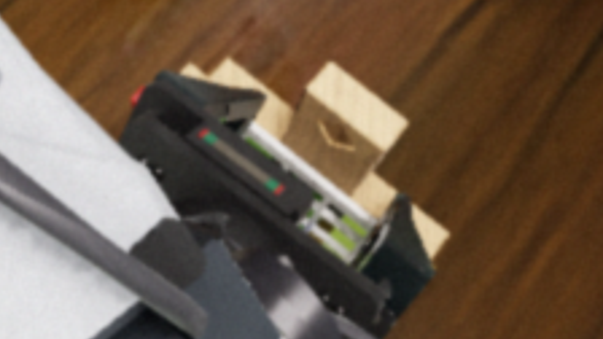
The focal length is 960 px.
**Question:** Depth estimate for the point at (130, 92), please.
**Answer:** The point at (130, 92) is at a depth of 22.1 inches.

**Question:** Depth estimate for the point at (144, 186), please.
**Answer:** The point at (144, 186) is at a depth of 6.2 inches.

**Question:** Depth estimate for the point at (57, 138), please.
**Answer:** The point at (57, 138) is at a depth of 5.9 inches.

